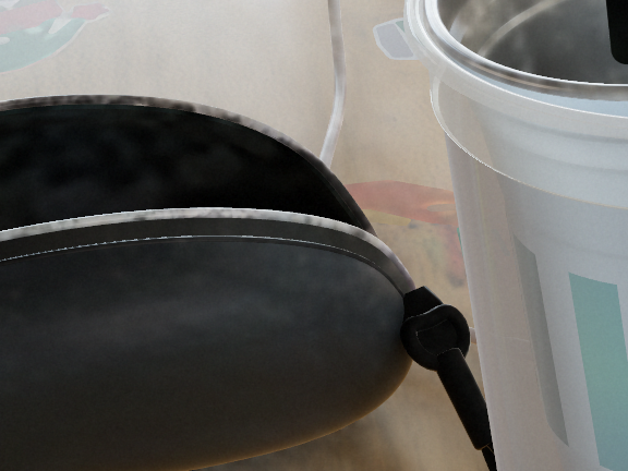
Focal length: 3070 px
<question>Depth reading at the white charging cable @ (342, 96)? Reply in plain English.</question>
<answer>About 83.3 cm from the camera.</answer>
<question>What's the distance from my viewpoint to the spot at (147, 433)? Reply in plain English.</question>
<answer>It's 65.3 cm away.</answer>
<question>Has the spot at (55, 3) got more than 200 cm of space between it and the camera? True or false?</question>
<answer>false</answer>
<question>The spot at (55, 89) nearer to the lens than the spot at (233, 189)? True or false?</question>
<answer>false</answer>
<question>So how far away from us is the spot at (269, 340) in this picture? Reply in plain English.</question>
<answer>About 64.6 cm.</answer>
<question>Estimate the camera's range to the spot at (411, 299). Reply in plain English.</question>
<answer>Somewhere near 67.9 cm.</answer>
